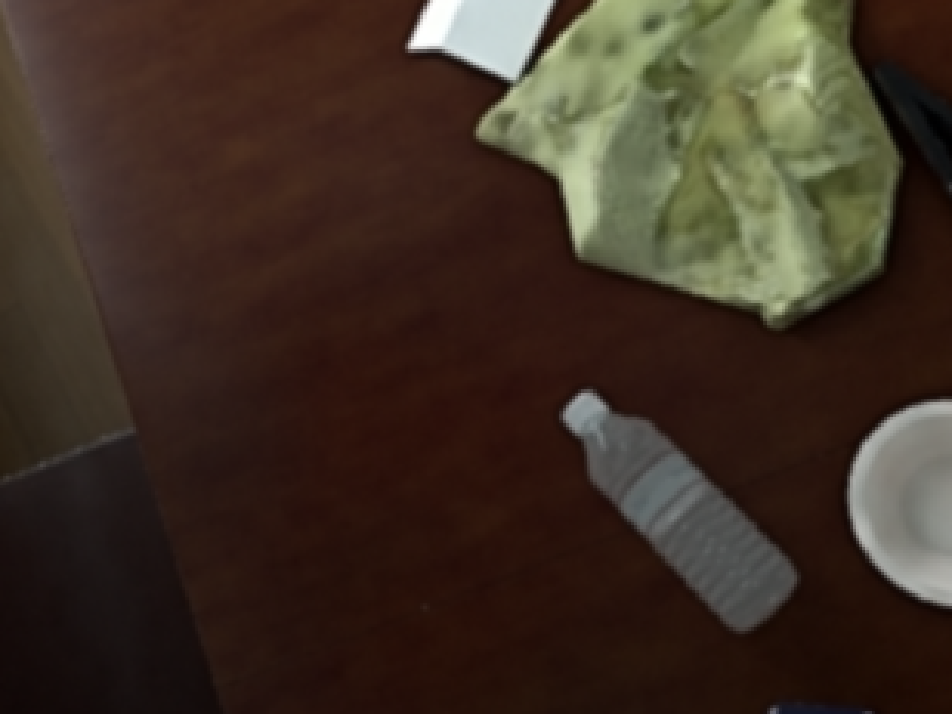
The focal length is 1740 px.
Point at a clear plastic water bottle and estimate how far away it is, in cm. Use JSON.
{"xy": [715, 539], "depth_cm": 118.6}
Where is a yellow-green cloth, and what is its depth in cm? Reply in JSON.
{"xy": [743, 20], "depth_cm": 137.5}
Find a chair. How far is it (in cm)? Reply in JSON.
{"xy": [54, 700], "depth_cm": 166.3}
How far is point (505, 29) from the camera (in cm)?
143.9
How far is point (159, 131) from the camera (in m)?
1.52
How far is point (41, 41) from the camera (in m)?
1.59
